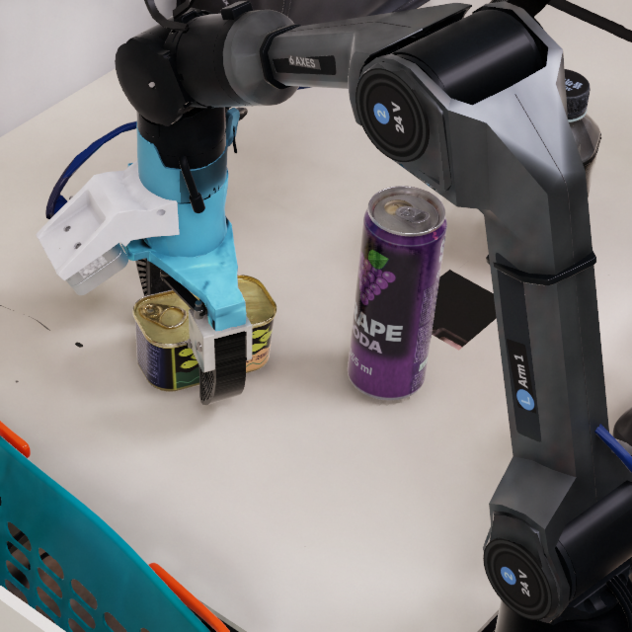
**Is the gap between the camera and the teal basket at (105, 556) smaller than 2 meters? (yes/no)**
Yes.

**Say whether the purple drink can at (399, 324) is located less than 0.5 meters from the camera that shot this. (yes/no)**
No.

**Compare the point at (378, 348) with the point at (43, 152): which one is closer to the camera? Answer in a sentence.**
Between the point at (378, 348) and the point at (43, 152), the one closer to the camera is the point at (378, 348).

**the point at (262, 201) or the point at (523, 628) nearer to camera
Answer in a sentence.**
Between the point at (262, 201) and the point at (523, 628), the one more in the foreground is the point at (523, 628).

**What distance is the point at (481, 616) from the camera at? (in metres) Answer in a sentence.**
In camera coordinates, the point at (481, 616) has a depth of 1.25 meters.

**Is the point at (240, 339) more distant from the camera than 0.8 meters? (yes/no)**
Yes.

